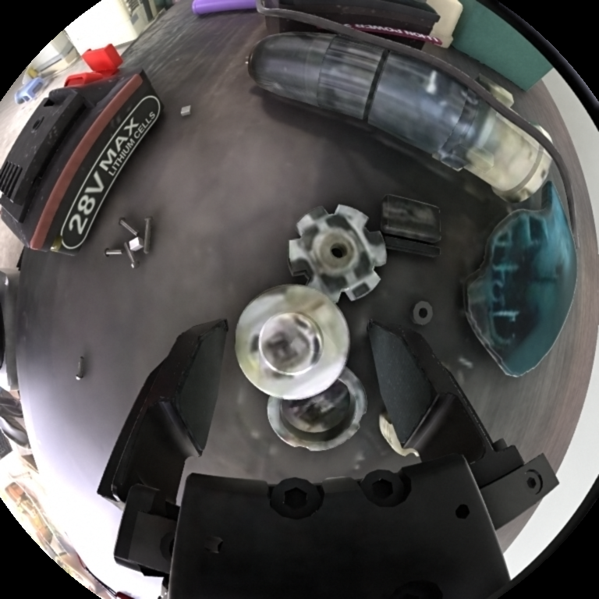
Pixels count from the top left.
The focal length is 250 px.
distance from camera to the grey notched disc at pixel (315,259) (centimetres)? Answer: 9.8 cm
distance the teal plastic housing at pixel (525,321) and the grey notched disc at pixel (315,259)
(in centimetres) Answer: 10.9 cm
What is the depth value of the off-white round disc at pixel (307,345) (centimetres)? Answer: 9.3 cm
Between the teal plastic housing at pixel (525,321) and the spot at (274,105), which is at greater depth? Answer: The spot at (274,105)
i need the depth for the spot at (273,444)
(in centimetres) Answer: 10.3 cm
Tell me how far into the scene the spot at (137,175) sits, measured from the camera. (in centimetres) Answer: 10.3 cm
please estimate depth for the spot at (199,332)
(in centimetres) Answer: 7.4 cm
